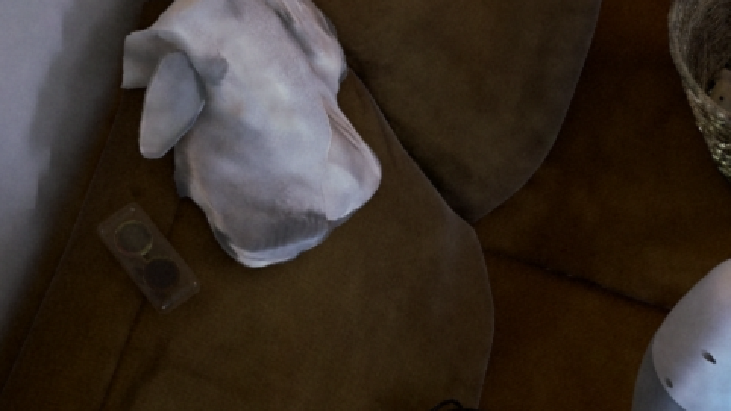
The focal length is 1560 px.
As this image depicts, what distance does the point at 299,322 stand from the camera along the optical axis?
1515 mm

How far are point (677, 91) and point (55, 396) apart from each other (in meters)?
0.917

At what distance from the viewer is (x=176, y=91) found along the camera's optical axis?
4.943ft

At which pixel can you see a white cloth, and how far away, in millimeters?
(202, 55), 1501 millimeters

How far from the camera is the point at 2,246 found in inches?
60.70

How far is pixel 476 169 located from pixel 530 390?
0.267 meters

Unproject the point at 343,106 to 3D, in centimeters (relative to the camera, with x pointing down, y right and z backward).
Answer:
(-10.1, -2.2, -160.3)

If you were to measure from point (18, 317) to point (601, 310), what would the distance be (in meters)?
0.683

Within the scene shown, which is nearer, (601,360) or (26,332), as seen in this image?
(26,332)

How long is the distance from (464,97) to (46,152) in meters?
0.457

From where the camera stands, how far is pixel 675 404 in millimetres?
1182

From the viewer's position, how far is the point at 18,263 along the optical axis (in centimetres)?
158.9

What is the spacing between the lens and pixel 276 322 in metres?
1.503

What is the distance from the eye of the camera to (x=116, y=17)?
167.7 centimetres

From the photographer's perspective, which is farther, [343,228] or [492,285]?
[492,285]

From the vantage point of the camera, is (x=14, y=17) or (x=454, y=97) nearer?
(x=14, y=17)

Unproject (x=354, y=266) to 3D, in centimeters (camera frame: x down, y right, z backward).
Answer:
(6.1, -1.1, -156.4)

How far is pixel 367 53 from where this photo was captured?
1649 mm

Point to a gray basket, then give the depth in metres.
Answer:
(705,23), 1.808 metres
